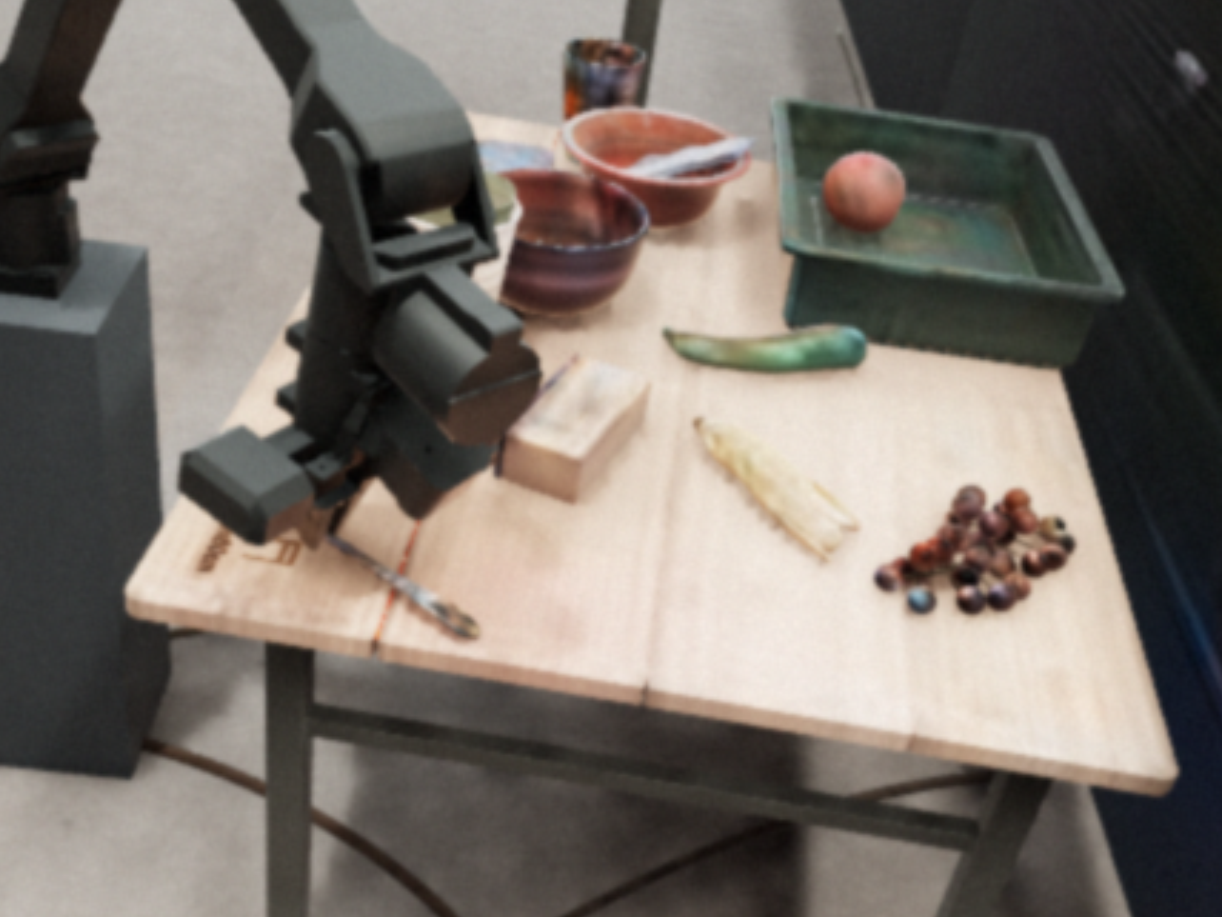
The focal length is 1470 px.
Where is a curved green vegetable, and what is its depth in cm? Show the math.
Position in the image: (792, 347)
Edge pixels: (674, 349), (867, 349)
Span in pixels = 867 - 674 = 193 px
Physical span: about 14.4 cm
Distance from the camera = focal length * physical span / span in pixels = 1470 * 14.4 / 193 = 109.7 cm
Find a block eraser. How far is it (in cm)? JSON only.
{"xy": [603, 424], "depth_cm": 94.0}
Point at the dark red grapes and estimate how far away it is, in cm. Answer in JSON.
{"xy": [935, 555], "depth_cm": 87.5}
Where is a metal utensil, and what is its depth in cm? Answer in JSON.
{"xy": [432, 607], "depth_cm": 81.5}
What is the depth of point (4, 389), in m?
1.05
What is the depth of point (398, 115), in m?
0.66
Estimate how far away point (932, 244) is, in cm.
129.8
